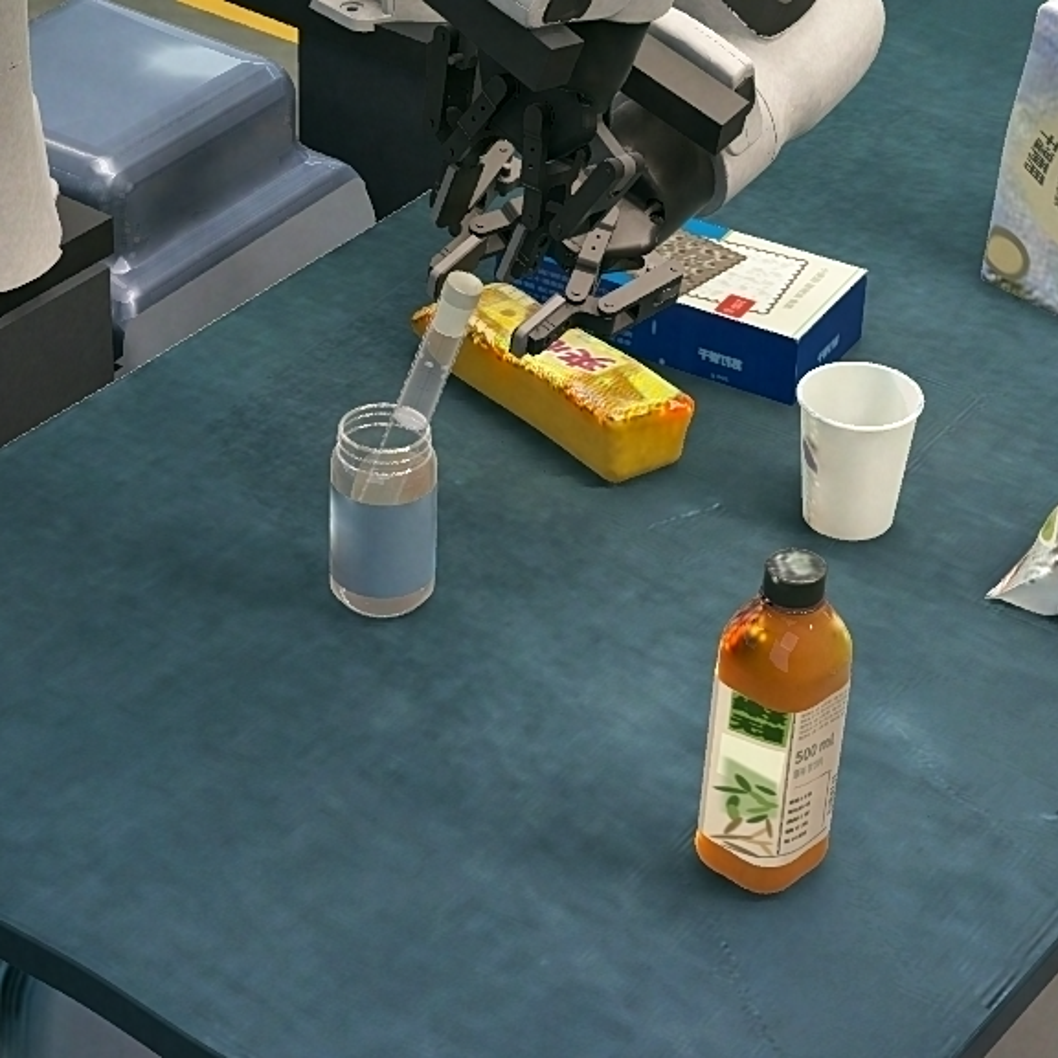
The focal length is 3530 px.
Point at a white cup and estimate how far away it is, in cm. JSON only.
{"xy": [840, 458], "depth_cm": 203.4}
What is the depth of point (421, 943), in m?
1.75
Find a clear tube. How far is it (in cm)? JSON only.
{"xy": [436, 368], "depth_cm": 189.4}
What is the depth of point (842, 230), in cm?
237.7
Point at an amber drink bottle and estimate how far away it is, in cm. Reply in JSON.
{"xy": [768, 754], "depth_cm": 173.8}
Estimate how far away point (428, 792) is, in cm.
185.1
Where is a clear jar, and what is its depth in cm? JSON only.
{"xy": [371, 570], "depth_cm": 194.8}
